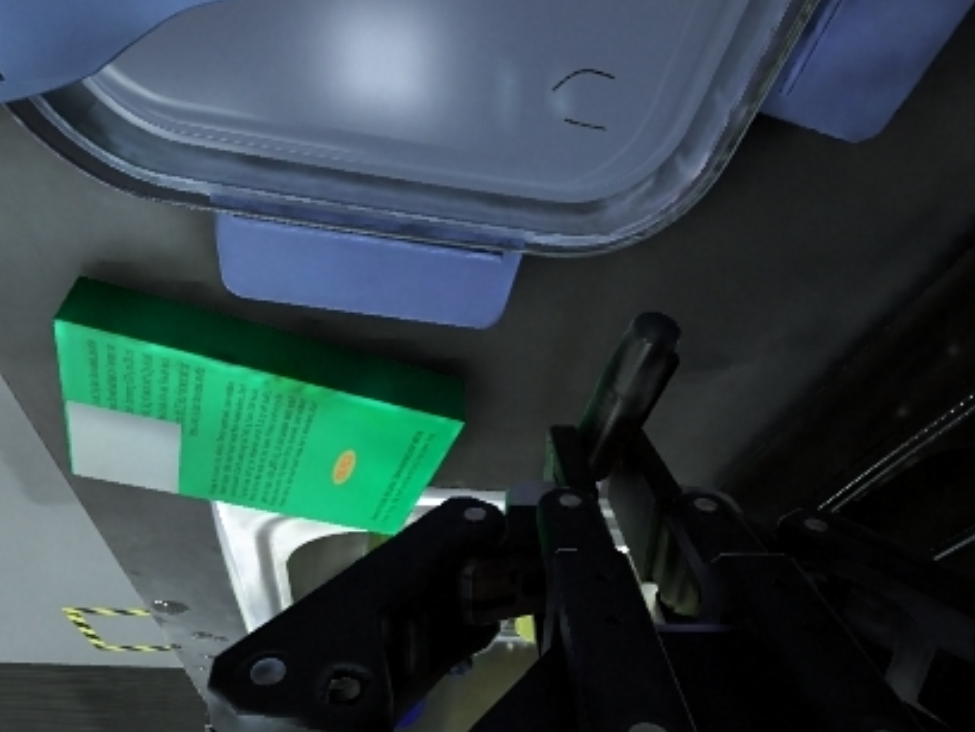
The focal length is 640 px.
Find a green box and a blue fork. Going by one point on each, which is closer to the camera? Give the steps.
Green box: pixel (144, 351), depth ≈ 19.2 cm
Blue fork: pixel (41, 22), depth ≈ 12.4 cm
Comparison: 12.4 < 19.2
Answer: blue fork
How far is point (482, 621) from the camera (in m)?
0.12
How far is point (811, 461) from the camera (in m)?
0.22
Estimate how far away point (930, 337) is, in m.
0.18
